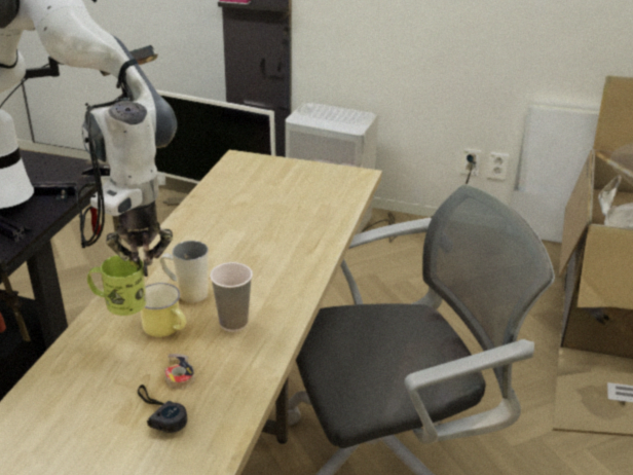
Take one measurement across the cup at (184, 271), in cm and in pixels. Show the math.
Real size ≈ 14.0 cm
Edge pixels: (184, 241), (184, 301)
Size in the image = 301 - 241 = 60 px
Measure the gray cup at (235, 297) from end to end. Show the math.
Real size ≈ 15.1 cm
Edge pixels: (228, 263), (242, 329)
Size in the image = sqrt((242 - 228)^2 + (329 - 263)^2) = 67 px
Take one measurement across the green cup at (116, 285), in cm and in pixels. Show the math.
Real size ≈ 12.2 cm
Edge pixels: (113, 256), (119, 315)
Size in the image = sqrt((119 - 113)^2 + (315 - 256)^2) = 59 px
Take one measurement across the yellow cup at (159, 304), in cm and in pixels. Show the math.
Real size ≈ 12.2 cm
Edge pixels: (155, 283), (167, 335)
Size in the image = sqrt((167 - 155)^2 + (335 - 283)^2) = 53 px
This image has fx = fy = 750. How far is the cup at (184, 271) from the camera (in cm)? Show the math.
Distance = focal length * real size / size in the image = 750 * 14.0 / 60 = 175.0 cm
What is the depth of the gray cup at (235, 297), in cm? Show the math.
Distance = focal length * real size / size in the image = 750 * 15.1 / 67 = 169.0 cm
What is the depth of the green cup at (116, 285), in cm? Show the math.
Distance = focal length * real size / size in the image = 750 * 12.2 / 59 = 155.1 cm
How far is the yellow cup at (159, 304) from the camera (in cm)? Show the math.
Distance = focal length * real size / size in the image = 750 * 12.2 / 53 = 172.6 cm
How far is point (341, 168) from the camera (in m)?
2.352
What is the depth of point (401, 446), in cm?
198.9
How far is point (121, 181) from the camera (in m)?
1.372
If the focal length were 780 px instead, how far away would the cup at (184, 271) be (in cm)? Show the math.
Distance = focal length * real size / size in the image = 780 * 14.0 / 60 = 182.0 cm
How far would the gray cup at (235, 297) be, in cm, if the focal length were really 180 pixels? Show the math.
Distance = focal length * real size / size in the image = 180 * 15.1 / 67 = 40.6 cm
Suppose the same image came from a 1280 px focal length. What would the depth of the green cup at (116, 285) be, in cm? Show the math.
Distance = focal length * real size / size in the image = 1280 * 12.2 / 59 = 264.7 cm
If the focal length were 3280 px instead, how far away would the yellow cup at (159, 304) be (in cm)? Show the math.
Distance = focal length * real size / size in the image = 3280 * 12.2 / 53 = 755.0 cm
